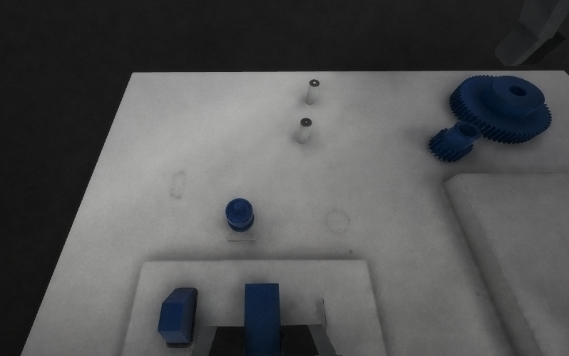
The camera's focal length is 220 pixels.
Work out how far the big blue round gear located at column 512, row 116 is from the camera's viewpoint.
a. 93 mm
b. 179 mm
b. 179 mm

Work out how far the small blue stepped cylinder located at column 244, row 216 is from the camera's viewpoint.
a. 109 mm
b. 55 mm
a. 109 mm

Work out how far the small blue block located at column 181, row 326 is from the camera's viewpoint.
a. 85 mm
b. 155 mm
a. 85 mm

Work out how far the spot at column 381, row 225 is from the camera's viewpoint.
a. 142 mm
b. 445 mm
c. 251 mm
a. 142 mm

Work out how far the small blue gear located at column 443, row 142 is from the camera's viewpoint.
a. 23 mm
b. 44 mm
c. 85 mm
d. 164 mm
d. 164 mm

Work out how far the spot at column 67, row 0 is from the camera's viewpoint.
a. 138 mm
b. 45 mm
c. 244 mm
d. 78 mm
c. 244 mm

